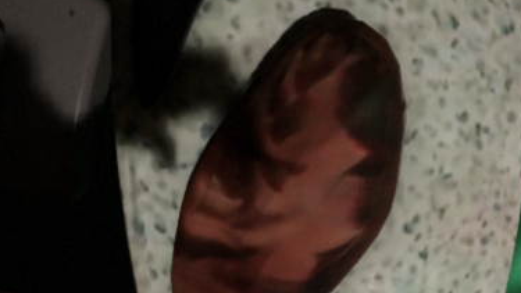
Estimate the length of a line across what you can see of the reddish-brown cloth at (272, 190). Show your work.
Actual size ≈ 12.3 cm
Edge pixels: (207, 141), (361, 256)
Size in the image = √((361 - 207)² + (256 - 141)²) = 192 px
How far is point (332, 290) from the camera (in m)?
0.261
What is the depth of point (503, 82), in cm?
25.0
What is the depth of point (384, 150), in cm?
21.3
